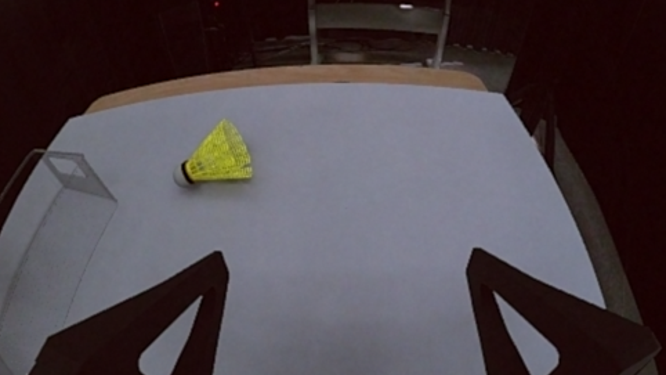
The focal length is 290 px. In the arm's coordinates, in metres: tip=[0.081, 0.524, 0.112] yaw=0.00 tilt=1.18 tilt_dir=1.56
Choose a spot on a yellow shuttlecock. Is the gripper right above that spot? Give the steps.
Yellow shuttlecock: pixel (184, 172)
Going straight down, the gripper lands at: (345, 324)
Gap right in the picture ≈ -0.156 m
Gap up in the picture ≈ 0.127 m
Picture right, in the arm's axes = (cos(yaw), sin(yaw)) = (cos(0.00), sin(0.00)) = (1.000, 0.000)
Picture up, in the arm's axes = (-sin(yaw), cos(yaw)) = (0.000, 1.000)
Move = gap right × picture right + gap up × picture up = -0.156 × (1.000, 0.000) + 0.127 × (0.000, 1.000) = (-0.156, 0.127) m
Goal = tip + move = (0.081, 0.524) + (-0.156, 0.127) = (-0.075, 0.651) m
Length of the move = √((-0.156)² + 0.127²) = 0.201 m
Lined up (within 0.02 m)? 0.201 ≥ 0.02, so no
